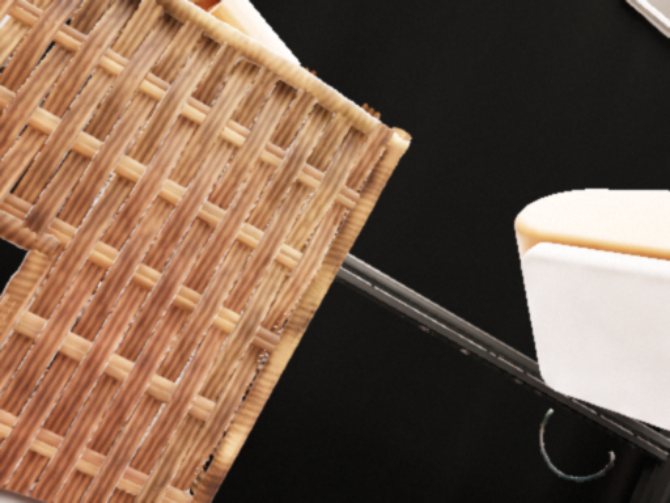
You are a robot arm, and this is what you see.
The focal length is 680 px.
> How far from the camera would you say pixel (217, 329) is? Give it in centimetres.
19.5 centimetres
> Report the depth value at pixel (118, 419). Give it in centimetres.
18.5 centimetres
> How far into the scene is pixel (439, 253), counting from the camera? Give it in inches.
55.4 inches
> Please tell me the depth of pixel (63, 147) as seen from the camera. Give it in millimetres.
182 millimetres
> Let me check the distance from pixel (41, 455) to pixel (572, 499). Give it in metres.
1.469 metres
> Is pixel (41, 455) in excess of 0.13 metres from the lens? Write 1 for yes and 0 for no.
1
